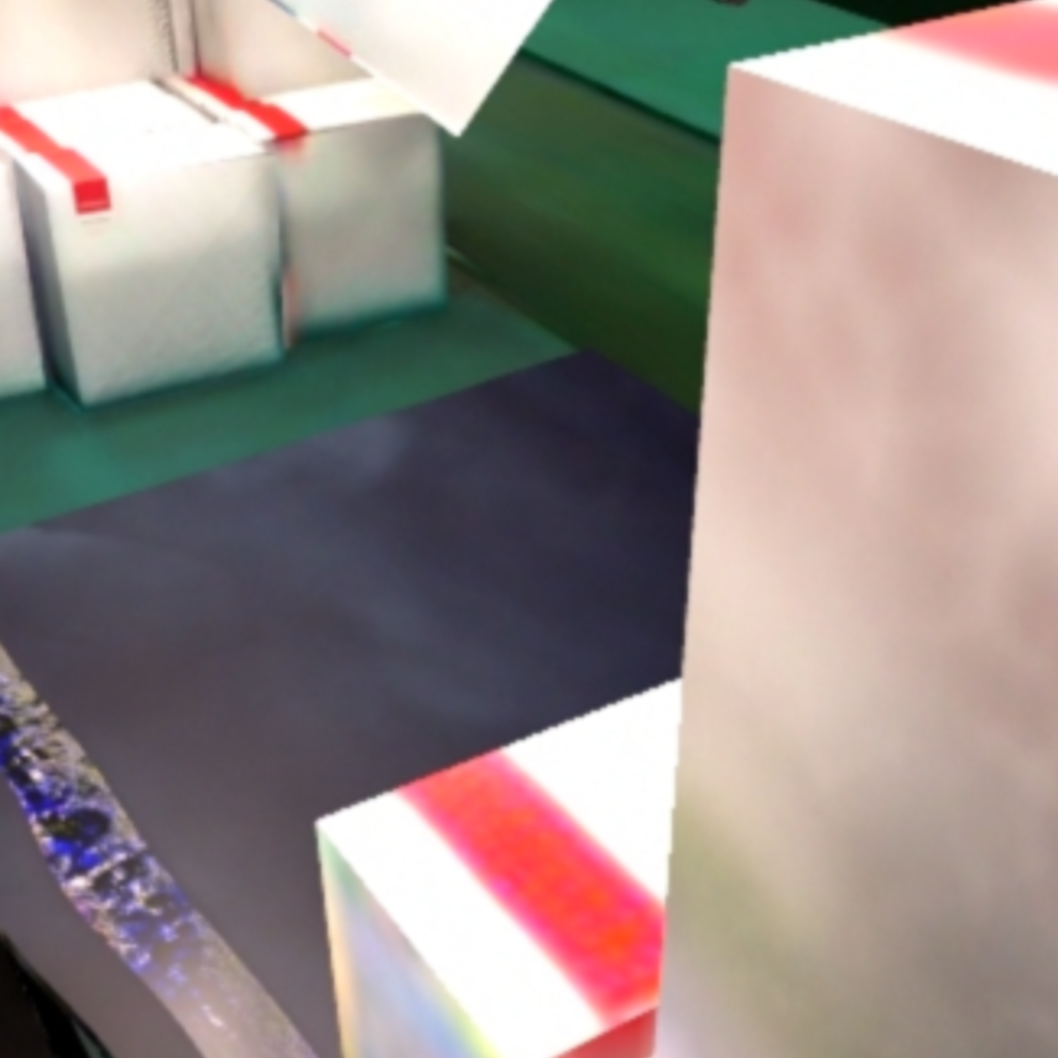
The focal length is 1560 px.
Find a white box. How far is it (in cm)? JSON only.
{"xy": [173, 296], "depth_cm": 91.6}
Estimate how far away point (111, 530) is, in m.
0.802
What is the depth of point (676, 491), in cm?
83.5
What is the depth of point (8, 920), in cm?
58.1
